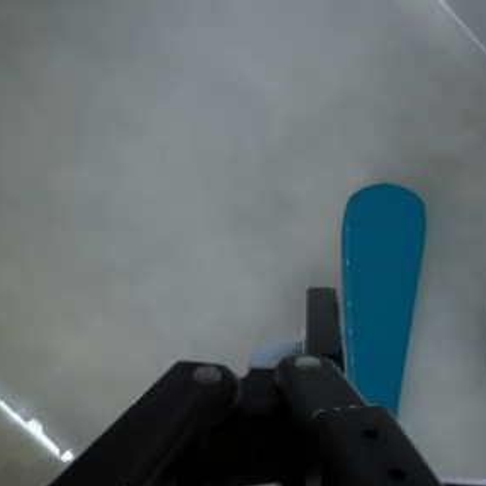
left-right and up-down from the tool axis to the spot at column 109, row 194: Left: 0.082 m / up: 0.027 m.
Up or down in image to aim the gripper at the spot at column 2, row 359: Down.
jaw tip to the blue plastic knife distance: 0.021 m.
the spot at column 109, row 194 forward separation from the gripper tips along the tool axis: 0.028 m.
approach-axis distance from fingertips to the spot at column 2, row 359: 0.019 m.
